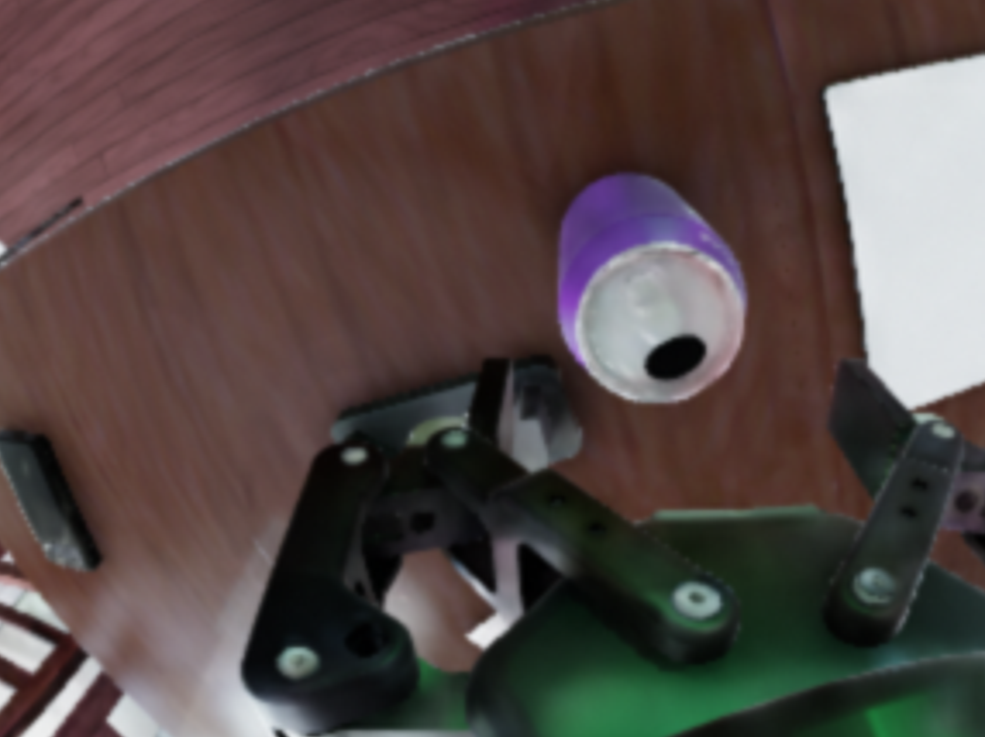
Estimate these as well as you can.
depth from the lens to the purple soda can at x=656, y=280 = 8 inches
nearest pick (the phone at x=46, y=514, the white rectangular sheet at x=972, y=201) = The white rectangular sheet
